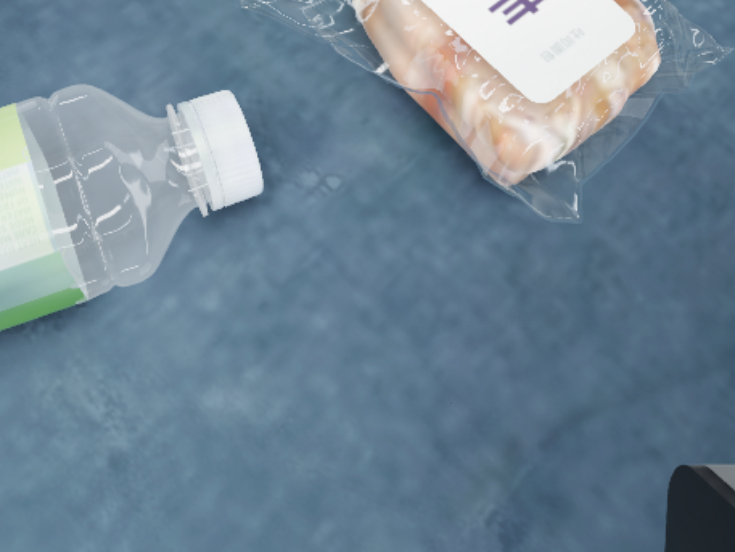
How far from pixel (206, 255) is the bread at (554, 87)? approximately 4.9 inches
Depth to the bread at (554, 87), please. approximately 12.0 inches
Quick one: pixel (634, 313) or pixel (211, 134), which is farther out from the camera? pixel (634, 313)
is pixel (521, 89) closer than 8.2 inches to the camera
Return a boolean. false
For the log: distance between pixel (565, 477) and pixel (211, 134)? approximately 6.0 inches
